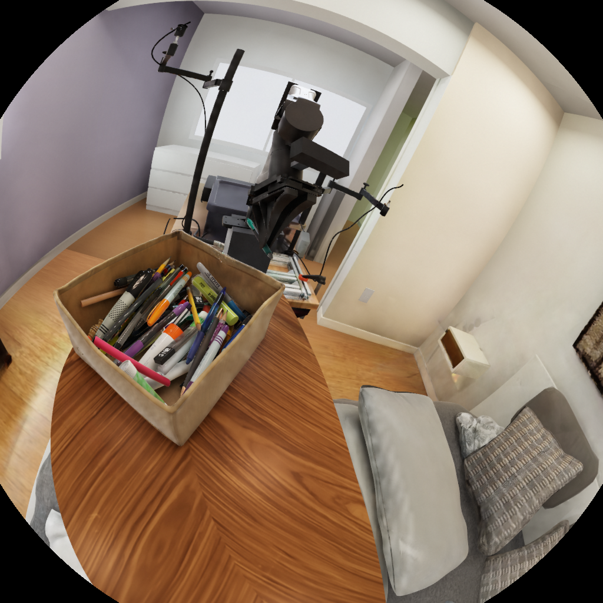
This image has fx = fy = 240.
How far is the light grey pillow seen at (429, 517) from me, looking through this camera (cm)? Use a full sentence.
The camera depth at the light grey pillow seen at (429, 517) is 39.0 cm.
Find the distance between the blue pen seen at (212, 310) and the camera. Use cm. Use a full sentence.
The blue pen seen at (212, 310) appears at a camera distance of 31.0 cm.
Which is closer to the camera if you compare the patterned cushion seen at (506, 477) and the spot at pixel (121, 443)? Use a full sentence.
Out of the patterned cushion seen at (506, 477) and the spot at pixel (121, 443), closest to the camera is the spot at pixel (121, 443).
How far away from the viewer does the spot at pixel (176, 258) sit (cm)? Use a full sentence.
The spot at pixel (176, 258) sits 37.3 cm from the camera.
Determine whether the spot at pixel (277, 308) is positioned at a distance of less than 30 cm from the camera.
No
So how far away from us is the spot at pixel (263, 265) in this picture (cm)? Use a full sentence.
In camera coordinates, the spot at pixel (263, 265) has a depth of 76.7 cm.
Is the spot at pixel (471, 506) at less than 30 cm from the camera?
No
